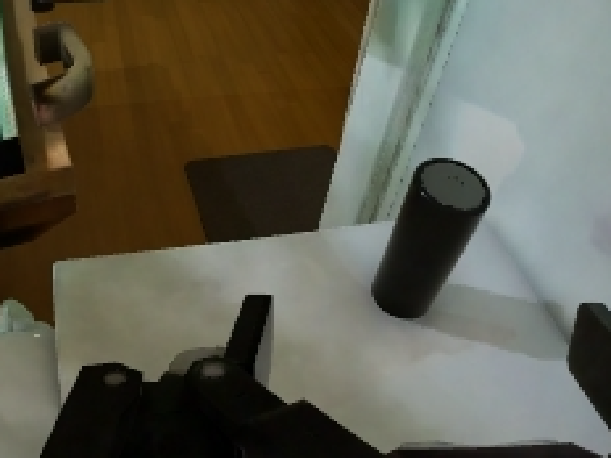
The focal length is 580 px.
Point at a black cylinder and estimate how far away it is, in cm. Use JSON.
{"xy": [443, 198], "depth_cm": 26.8}
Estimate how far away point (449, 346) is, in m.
0.316
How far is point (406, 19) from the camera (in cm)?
44.3
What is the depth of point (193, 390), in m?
0.102
